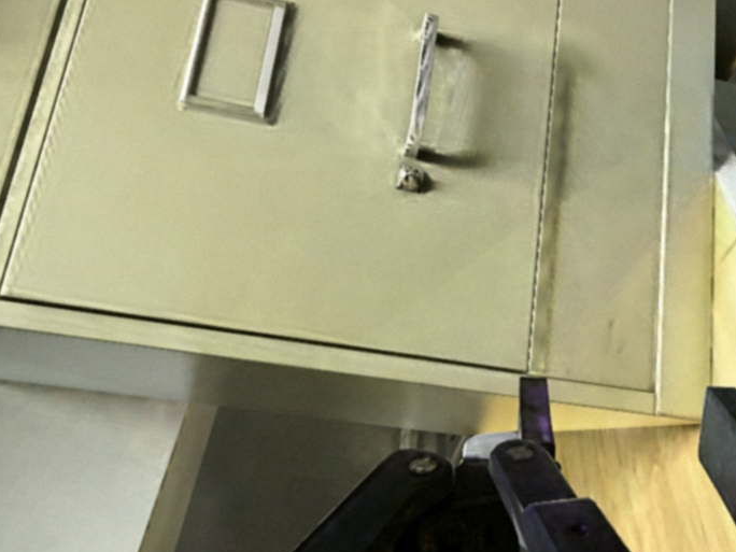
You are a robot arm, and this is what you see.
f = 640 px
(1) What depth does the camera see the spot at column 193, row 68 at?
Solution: 418 mm
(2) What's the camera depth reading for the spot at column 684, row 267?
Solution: 413 mm
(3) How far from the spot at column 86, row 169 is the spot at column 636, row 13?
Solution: 392 mm
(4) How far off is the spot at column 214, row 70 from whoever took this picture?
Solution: 421 mm
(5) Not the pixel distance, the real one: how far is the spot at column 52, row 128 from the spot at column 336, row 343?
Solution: 205 mm
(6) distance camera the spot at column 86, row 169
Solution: 398 mm
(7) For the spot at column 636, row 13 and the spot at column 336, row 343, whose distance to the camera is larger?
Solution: the spot at column 636, row 13
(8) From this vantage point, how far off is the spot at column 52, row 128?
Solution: 403 mm
